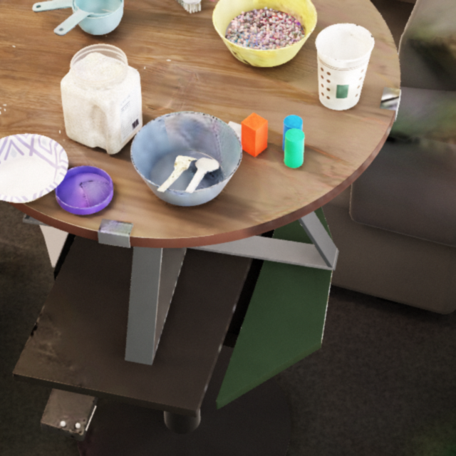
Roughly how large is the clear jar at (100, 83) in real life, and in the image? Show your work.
Physical size ≈ 16.9 cm
Opposite edges: (97, 44), (105, 149)
Size in pixels = √((105 - 97)² + (149 - 44)²) = 105 px
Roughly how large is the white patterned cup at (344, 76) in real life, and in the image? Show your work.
Physical size ≈ 14.0 cm
Opposite edges: (344, 23), (344, 109)
Size in pixels = 109 - 23 = 86 px
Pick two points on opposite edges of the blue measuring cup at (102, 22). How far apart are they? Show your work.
Physical size ≈ 7.4 cm
Opposite edges: (84, 31), (123, 12)
Size in pixels = √((123 - 84)² + (31 - 12)²) = 43 px
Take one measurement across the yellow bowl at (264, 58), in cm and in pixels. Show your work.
Physical size ≈ 15.6 cm
Opposite edges: (218, 33), (311, 33)
Size in pixels = 311 - 218 = 93 px
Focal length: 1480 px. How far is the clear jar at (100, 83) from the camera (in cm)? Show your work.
Distance = focal length · physical size / size in pixels = 1480 · 16.9 / 105 = 238.2 cm
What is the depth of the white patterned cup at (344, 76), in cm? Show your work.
Distance = focal length · physical size / size in pixels = 1480 · 14.0 / 86 = 240.9 cm
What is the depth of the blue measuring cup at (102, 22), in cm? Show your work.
Distance = focal length · physical size / size in pixels = 1480 · 7.4 / 43 = 254.7 cm
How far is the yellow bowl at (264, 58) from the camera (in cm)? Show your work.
Distance = focal length · physical size / size in pixels = 1480 · 15.6 / 93 = 248.3 cm
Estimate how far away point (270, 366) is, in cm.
261.8
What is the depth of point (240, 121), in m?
2.425
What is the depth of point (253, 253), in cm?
278.1
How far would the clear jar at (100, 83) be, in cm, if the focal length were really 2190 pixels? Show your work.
Distance = focal length · physical size / size in pixels = 2190 · 16.9 / 105 = 352.5 cm
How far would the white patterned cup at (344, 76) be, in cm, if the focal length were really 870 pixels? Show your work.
Distance = focal length · physical size / size in pixels = 870 · 14.0 / 86 = 141.6 cm
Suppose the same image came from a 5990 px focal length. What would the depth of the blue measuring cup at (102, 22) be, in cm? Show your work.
Distance = focal length · physical size / size in pixels = 5990 · 7.4 / 43 = 1030.8 cm
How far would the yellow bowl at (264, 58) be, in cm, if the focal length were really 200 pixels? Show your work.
Distance = focal length · physical size / size in pixels = 200 · 15.6 / 93 = 33.5 cm
